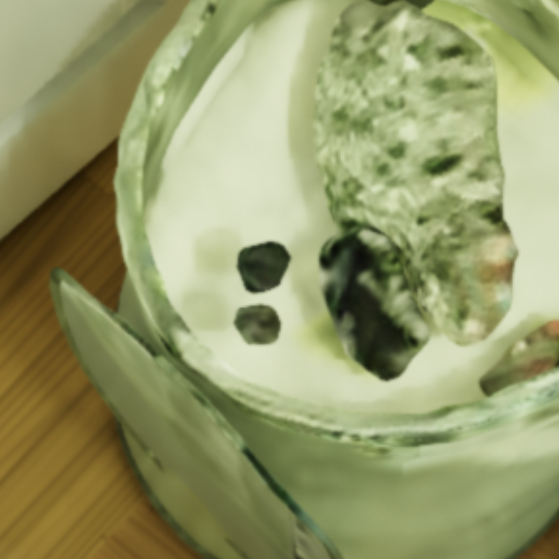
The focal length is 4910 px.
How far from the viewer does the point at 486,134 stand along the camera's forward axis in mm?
3921

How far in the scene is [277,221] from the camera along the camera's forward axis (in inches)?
160.25

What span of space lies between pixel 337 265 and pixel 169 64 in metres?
0.211

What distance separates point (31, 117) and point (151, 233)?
0.196 metres

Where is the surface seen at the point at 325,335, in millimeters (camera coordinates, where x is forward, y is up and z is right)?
(4008, -46, 38)

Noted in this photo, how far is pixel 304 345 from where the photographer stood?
401.1 cm

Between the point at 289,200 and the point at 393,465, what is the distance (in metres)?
0.273

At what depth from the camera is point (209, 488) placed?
4.059 meters

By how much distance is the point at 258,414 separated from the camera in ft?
12.593

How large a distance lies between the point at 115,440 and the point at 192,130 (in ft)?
1.159

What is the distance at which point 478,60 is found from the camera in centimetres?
393.0

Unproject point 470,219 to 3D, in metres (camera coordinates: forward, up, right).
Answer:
(3.904, 0.048, 0.152)

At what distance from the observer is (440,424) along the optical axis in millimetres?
3829

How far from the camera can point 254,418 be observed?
12.775 ft
